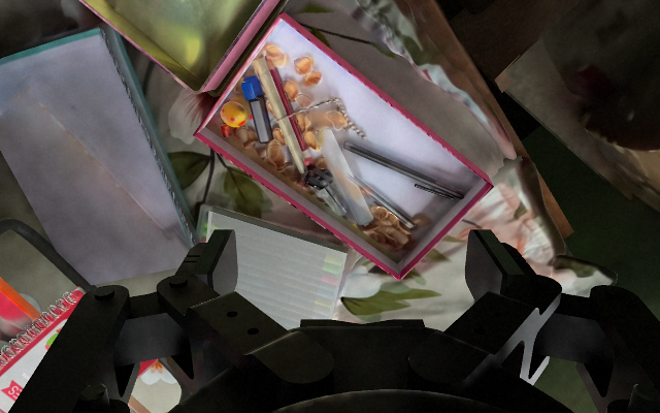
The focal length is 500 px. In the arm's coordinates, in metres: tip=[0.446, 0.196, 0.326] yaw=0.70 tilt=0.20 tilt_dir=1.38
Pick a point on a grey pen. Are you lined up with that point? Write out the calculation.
Grey pen: pixel (383, 159)
Where the gripper would land: (285, 140)
Error right in the image ≈ 0.106 m
Error up in the image ≈ -0.020 m
Image right, in the arm's axes = (cos(yaw), sin(yaw)) = (cos(0.70), sin(0.70)) = (0.765, 0.644)
Image up, in the arm's axes = (-sin(yaw), cos(yaw)) = (-0.644, 0.765)
Move = error right · image right + error up · image up = 0.106 · (0.765, 0.644) + (-0.020) · (-0.644, 0.765) = (0.094, 0.053) m
Target = tip + move = (0.446, 0.196) + (0.094, 0.053) = (0.540, 0.249) m
Length of the move = √(0.094² + 0.053²) = 0.108 m
Lined up (within 0.02 m)? 0.108 ≥ 0.02, so no
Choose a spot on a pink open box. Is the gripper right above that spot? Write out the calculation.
Pink open box: pixel (274, 81)
Where the gripper would land: (285, 140)
Error right in the image ≈ -0.010 m
Error up in the image ≈ 0.064 m
Image right, in the arm's axes = (cos(yaw), sin(yaw)) = (cos(0.70), sin(0.70)) = (0.765, 0.644)
Image up, in the arm's axes = (-sin(yaw), cos(yaw)) = (-0.644, 0.765)
Move = error right · image right + error up · image up = -0.010 · (0.765, 0.644) + 0.064 · (-0.644, 0.765) = (-0.049, 0.043) m
Target = tip + move = (0.446, 0.196) + (-0.049, 0.043) = (0.397, 0.239) m
Length of the move = √((-0.049)² + 0.043²) = 0.065 m
Lined up (within 0.02 m)? 0.065 ≥ 0.02, so no
